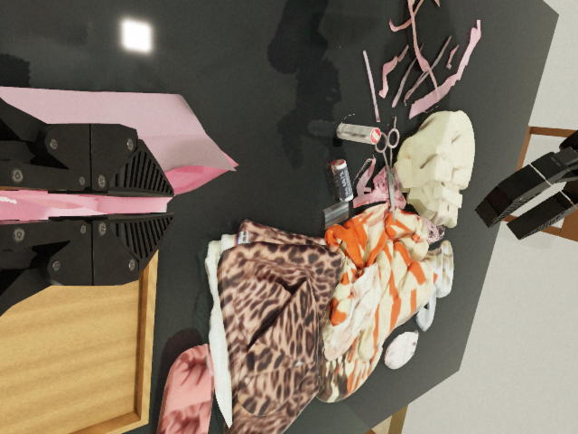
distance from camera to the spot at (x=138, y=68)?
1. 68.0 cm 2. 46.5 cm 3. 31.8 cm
3.
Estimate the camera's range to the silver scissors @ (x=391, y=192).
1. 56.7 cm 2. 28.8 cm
1.
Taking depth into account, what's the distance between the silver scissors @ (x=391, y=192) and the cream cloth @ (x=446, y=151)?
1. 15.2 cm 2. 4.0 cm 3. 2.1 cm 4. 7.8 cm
1.
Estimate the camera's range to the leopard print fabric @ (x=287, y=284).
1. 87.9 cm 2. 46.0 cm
2.
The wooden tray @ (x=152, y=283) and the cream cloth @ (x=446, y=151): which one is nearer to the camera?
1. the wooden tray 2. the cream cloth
1.
